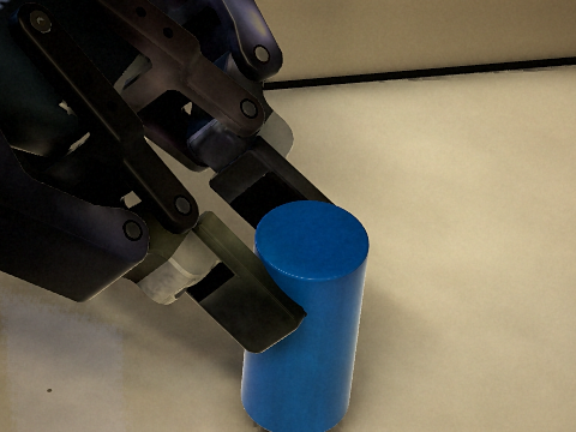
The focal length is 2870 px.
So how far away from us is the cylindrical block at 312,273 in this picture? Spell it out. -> seventy-three centimetres
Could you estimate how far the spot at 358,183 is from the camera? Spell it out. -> eighty-six centimetres
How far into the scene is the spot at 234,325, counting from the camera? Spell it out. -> seventy-four centimetres
